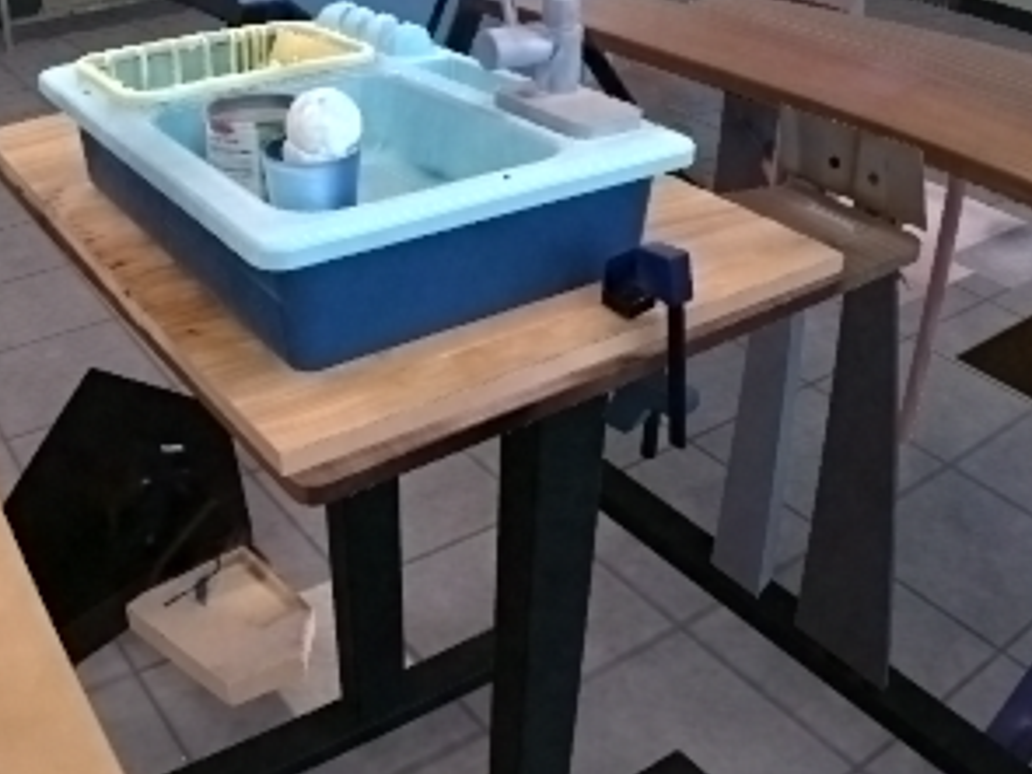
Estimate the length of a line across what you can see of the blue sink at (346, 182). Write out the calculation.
Actual span ≈ 30.9 cm
Edges: (140, 229), (640, 115)
Apparent span = √((640 - 140)² + (229 - 115)²) = 513 px
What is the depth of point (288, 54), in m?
0.81
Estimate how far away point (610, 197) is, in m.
0.61
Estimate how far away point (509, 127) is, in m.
0.65
